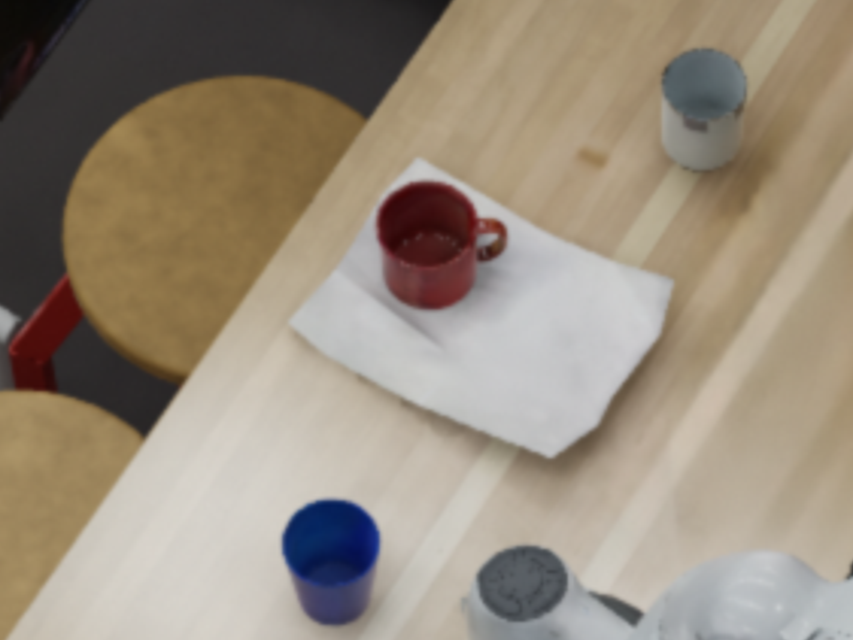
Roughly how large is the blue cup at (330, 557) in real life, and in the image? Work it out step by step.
True size: about 10.8 cm
Edge pixels: (330, 498), (330, 624)
Apparent size = 624 - 498 = 126 px
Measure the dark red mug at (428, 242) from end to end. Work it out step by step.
True size: about 10.7 cm
Edge pixels: (388, 290), (467, 197)
Apparent size = sqrt((467 - 388)^2 + (290 - 197)^2) = 122 px
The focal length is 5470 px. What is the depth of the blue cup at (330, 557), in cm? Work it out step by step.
Distance from the camera = focal length * true size / apparent size = 5470 * 10.8 / 126 = 468.9 cm
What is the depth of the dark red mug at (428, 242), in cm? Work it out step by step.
Distance from the camera = focal length * true size / apparent size = 5470 * 10.7 / 122 = 479.7 cm
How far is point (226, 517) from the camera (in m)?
4.618
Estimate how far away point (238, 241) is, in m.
5.116
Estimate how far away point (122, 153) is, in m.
5.164
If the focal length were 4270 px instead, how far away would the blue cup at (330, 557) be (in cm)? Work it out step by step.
Distance from the camera = focal length * true size / apparent size = 4270 * 10.8 / 126 = 366.0 cm
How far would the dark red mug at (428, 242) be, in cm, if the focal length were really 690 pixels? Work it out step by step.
Distance from the camera = focal length * true size / apparent size = 690 * 10.7 / 122 = 60.5 cm
